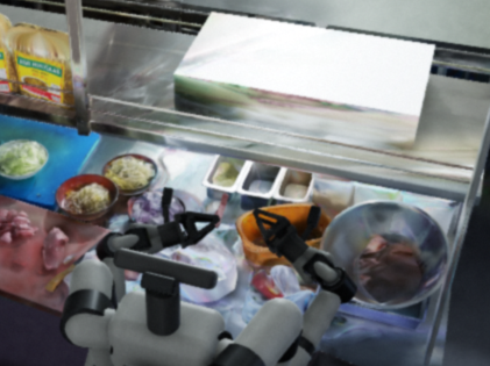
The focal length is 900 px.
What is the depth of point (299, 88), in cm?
196.8
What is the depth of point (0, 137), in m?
2.817
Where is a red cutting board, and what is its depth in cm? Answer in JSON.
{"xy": [18, 258], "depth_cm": 239.8}
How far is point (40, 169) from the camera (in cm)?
261.5
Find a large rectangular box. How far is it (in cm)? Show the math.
Position in the image: (225, 84)
Edge pixels: (185, 55), (424, 97)
Span in the image = √((424 - 185)² + (97 - 55)²) = 243 px
Physical span ≈ 54.2 cm
Depth = focal length · physical span / span in the image = 900 · 54.2 / 243 = 200.7 cm
